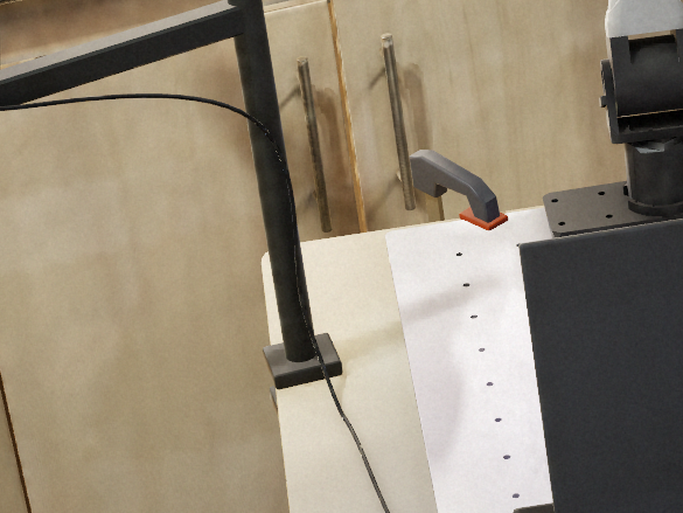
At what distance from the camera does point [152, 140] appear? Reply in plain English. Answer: The camera is 2.96 metres from point [152, 140].
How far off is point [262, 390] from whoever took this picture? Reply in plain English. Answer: Roughly 3.14 metres from the viewpoint.
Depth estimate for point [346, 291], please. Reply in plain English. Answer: Roughly 2.41 metres from the viewpoint.
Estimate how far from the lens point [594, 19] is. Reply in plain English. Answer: Roughly 3.02 metres.
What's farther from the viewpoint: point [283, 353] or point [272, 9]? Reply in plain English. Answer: Point [272, 9] is further away.
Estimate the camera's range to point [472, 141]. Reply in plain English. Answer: 3.05 metres or so.
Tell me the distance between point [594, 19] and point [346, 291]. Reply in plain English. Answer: ~0.72 metres
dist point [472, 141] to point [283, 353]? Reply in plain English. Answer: Best guess: 0.79 metres.
